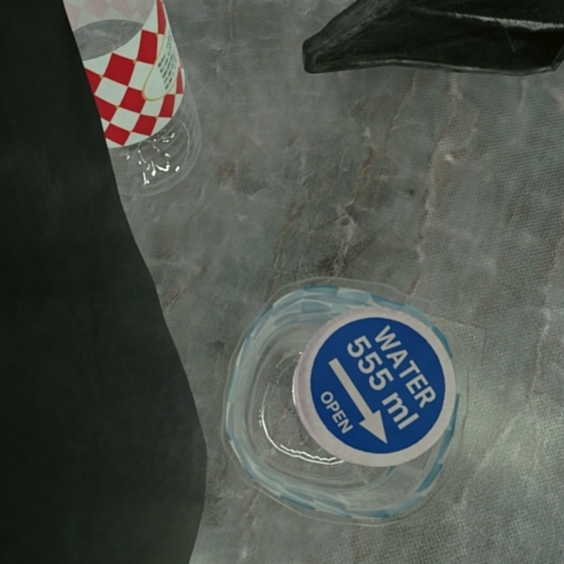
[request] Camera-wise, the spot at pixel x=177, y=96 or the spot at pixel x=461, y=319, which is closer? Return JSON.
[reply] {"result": "spot at pixel x=177, y=96"}
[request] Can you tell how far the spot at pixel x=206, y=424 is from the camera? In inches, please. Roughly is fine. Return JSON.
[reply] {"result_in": 12}
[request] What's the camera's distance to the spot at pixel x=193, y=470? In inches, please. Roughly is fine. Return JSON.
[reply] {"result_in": 3}
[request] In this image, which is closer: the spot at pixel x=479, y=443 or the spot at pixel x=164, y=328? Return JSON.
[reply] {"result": "spot at pixel x=164, y=328"}
